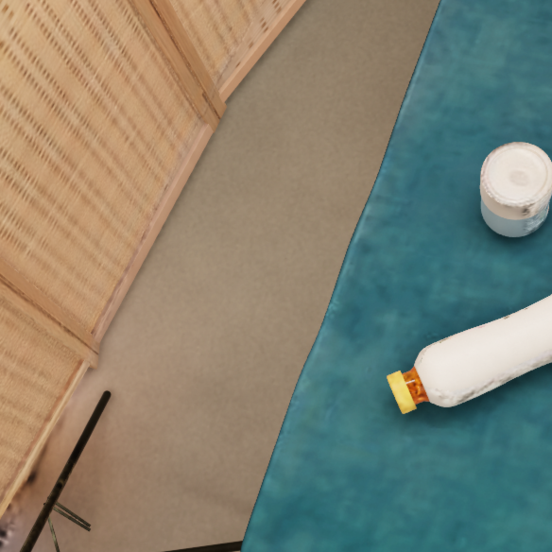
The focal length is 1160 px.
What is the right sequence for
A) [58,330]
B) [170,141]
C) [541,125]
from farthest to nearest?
[170,141]
[58,330]
[541,125]

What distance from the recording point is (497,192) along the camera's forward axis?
1162mm

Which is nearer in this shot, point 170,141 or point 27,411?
point 27,411

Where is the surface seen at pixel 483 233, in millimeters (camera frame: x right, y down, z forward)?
(221, -45, 1239)

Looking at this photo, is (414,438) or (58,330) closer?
(414,438)

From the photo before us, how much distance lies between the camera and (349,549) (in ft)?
3.800

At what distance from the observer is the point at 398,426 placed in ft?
3.899

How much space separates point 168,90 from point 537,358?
1.043 m

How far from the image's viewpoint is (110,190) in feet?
6.368

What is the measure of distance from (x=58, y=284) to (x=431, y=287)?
85.2 cm

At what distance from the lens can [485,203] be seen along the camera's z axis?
1.190 m

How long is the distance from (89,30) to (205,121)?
476 millimetres

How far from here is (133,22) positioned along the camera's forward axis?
1807 millimetres

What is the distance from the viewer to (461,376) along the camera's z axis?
3.708 ft

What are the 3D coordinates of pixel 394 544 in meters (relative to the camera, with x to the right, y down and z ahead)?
(0.115, 0.261, 1.150)

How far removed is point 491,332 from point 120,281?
42.16 inches

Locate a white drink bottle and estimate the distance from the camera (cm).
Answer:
(456, 375), 113.0 cm

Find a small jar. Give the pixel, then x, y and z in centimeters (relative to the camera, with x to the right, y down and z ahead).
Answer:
(506, 228), at (23.9, -5.0, 120.7)

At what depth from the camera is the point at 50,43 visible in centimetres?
163.0
